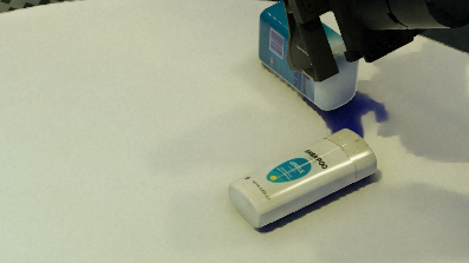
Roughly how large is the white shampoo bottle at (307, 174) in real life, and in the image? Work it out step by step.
Actual span: about 10.2 cm
Endpoints: (236, 210), (347, 155)
Span in pixels = sqrt((347 - 236)^2 + (210 - 155)^2) = 124 px
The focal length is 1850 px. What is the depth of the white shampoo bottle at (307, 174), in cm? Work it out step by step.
Depth = focal length * actual span / span in pixels = 1850 * 10.2 / 124 = 152.2 cm
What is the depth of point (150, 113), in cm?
158.8
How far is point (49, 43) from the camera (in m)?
1.664
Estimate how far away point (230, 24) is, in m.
1.682
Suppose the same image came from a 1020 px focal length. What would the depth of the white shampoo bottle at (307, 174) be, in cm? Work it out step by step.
Depth = focal length * actual span / span in pixels = 1020 * 10.2 / 124 = 83.9 cm
